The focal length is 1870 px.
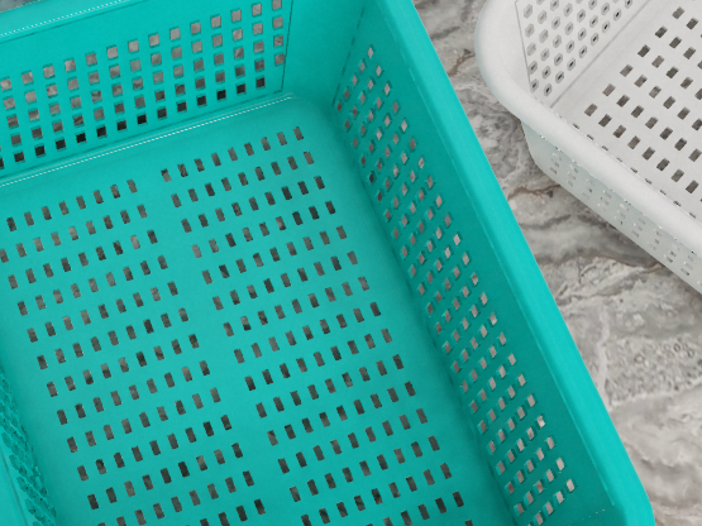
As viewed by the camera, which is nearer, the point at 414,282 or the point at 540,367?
the point at 540,367

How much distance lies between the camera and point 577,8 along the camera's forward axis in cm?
95.2

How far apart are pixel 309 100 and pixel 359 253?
0.089 m

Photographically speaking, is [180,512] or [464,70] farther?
[464,70]

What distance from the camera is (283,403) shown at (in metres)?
0.907

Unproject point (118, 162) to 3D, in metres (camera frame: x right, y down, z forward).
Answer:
(-0.118, -0.051, 0.950)

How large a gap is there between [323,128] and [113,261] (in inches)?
5.17

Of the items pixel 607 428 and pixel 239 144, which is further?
pixel 239 144

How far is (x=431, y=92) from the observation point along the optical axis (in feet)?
2.847

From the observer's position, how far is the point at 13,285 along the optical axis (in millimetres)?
922

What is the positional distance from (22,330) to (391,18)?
0.234 meters

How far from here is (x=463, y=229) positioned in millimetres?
867

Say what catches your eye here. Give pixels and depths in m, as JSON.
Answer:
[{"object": "white basket", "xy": [510, 22], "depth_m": 0.899}]

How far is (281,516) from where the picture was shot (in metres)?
0.885

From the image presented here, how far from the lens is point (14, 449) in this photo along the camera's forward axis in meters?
0.821

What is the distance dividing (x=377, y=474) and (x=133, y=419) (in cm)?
12.0

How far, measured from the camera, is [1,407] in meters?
0.837

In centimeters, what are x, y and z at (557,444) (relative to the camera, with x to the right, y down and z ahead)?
(9.2, 8.1, 83.5)
